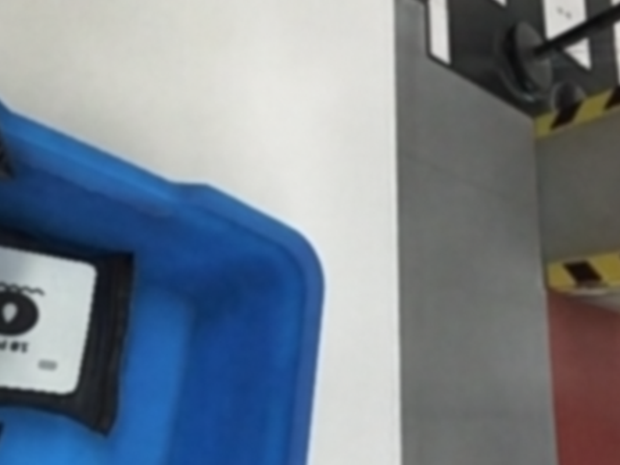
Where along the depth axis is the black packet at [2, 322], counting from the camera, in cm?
That's 18.6 cm.
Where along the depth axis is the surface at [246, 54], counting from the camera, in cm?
That's 35.9 cm.
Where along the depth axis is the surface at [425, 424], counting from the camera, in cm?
That's 158.3 cm.
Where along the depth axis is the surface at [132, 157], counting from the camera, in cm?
That's 28.3 cm.
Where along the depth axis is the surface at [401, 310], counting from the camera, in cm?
That's 162.0 cm.
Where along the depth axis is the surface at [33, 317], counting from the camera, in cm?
That's 19.4 cm.
